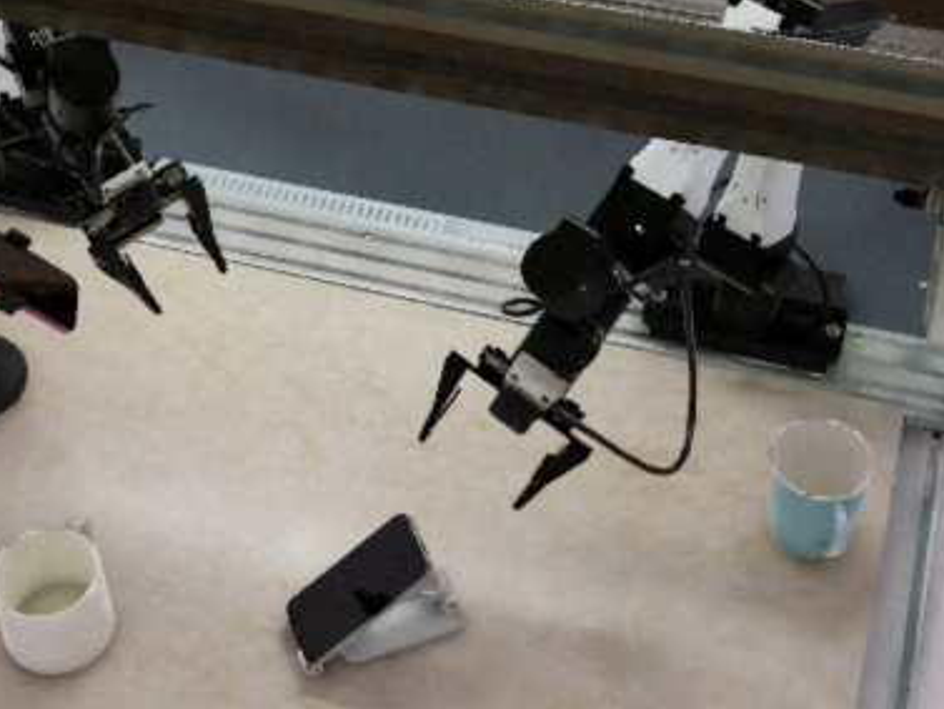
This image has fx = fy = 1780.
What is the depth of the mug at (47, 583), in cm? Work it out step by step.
Physical size ≈ 12.3 cm
Endpoints: (36, 531), (67, 670)
Apparent size = √((67 − 36)² + (670 − 531)²) = 142 px
Depth = focal length × physical size / apparent size = 1780 × 12.3 / 142 = 154.2 cm
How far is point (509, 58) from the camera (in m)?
0.602
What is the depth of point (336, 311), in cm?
186.0
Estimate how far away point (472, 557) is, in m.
1.633
